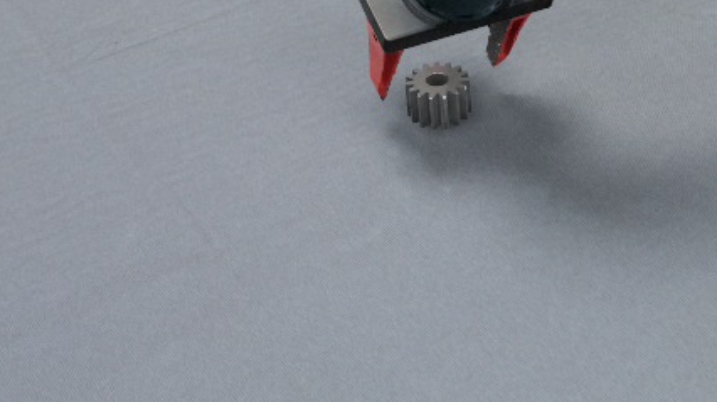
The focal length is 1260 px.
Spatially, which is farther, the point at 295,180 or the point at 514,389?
the point at 295,180

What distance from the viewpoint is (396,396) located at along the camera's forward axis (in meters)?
0.64

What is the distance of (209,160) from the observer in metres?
0.82

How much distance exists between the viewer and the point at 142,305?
2.353ft

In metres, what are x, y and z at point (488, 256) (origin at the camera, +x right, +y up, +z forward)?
(0.075, -0.032, 0.717)

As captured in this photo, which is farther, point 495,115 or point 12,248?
point 495,115

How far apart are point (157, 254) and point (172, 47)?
0.754 feet

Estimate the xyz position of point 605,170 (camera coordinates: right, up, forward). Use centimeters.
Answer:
(15.2, 1.9, 76.6)

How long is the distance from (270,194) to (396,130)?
0.10 meters

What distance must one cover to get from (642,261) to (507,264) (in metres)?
0.08

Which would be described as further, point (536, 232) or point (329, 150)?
point (329, 150)

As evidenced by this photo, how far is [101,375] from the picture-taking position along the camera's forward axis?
0.68 metres

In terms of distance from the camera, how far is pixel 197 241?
75.5 centimetres

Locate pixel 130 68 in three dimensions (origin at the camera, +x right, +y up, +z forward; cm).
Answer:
(-16.4, 9.6, 91.2)

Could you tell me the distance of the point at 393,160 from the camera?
79.6 cm

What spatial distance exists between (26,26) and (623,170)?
480 mm

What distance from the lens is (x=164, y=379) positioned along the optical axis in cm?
67.1

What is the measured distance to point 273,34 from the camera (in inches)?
36.54

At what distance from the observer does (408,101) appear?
2.701 ft

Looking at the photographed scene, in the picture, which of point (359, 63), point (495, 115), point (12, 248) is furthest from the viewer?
point (359, 63)

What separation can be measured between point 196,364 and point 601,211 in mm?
252

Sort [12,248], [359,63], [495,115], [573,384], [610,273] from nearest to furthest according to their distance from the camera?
[573,384], [610,273], [12,248], [495,115], [359,63]

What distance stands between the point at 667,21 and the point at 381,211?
280 mm
